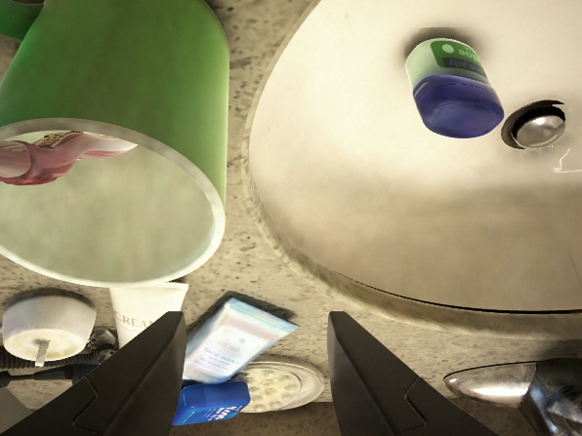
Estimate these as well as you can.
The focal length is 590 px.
Q1. In this wrist-cam shot, is the small capped container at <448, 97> on the left or the right side of the fingers?
A1. right

Q2. In this wrist-cam shot, is the light blue tube at <214, 356> on the left or the right side of the fingers?
A2. left

Q3. In this wrist-cam shot, is the white round charger at <27, 326> on the left or the right side of the fingers?
A3. left

Q4. In this wrist-cam shot, is the toothbrush at <60, 148> on the left or the right side of the fingers?
A4. left

Q5. In this wrist-cam shot, is the blue floss box at <193, 408> on the left or the right side of the fingers?
A5. left

Q6. In this wrist-cam shot, is the basin drain stopper on the left or the right side of the fingers?
A6. right

